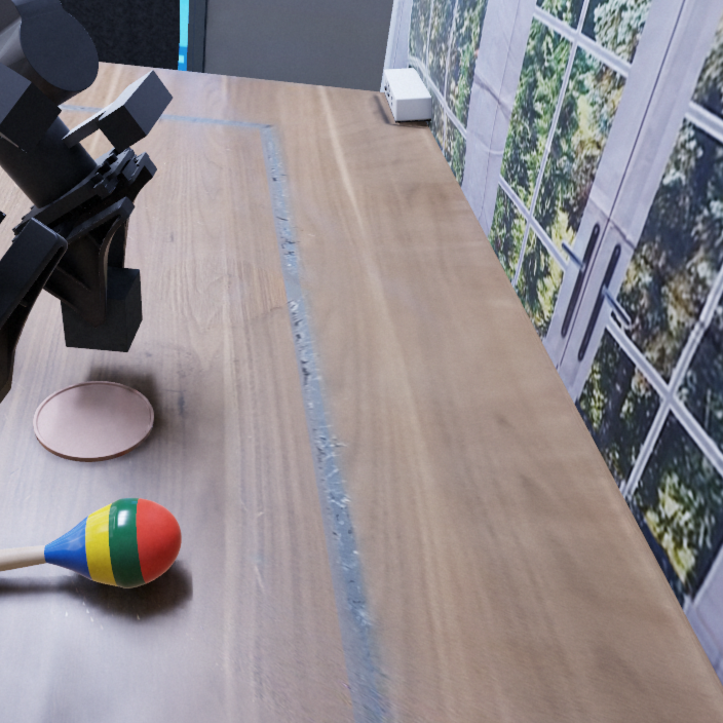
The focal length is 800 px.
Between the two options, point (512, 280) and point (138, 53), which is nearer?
point (512, 280)

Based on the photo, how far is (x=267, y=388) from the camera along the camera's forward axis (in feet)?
2.42

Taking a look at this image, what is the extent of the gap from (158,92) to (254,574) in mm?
365

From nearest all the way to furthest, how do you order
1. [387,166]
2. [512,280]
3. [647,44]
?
[647,44] → [512,280] → [387,166]

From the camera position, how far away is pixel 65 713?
0.48m

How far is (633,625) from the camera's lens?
58.7cm

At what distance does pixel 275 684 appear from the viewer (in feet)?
1.67

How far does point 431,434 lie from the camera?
72.1 cm

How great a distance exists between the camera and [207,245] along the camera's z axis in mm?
921

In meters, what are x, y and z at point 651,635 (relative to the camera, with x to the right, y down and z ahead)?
(0.210, 0.198, 0.583)

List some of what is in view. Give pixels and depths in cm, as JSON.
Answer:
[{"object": "pink round coaster", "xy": [80, 430], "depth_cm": 65.3}, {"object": "striped maraca", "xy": [136, 542], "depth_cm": 51.6}, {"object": "white box", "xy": [397, 85], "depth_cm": 134.4}, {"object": "dark block", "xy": [127, 289], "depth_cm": 66.5}]

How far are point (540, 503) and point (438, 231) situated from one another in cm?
46.7

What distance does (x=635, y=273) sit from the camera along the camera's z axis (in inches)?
27.26

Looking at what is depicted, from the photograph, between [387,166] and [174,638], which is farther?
[387,166]

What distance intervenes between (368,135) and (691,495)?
833mm

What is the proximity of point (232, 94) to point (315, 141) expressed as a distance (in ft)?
0.66

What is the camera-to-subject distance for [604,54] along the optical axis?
74.5 centimetres

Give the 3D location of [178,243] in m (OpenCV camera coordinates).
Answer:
(-0.209, -0.134, 0.915)
